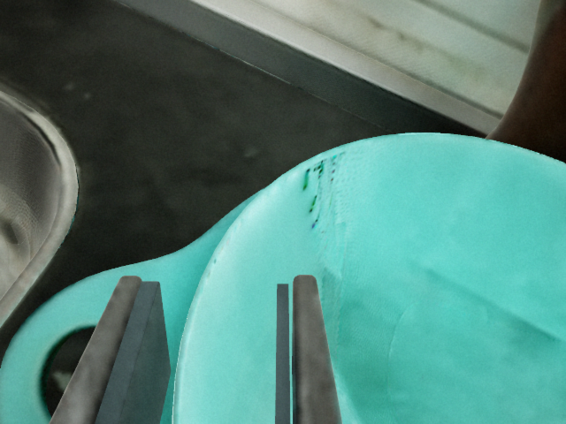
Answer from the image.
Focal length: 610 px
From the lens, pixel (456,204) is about 25.1 cm away.
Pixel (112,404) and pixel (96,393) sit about 0.3 cm from each other.
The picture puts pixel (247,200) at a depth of 20.0 cm.
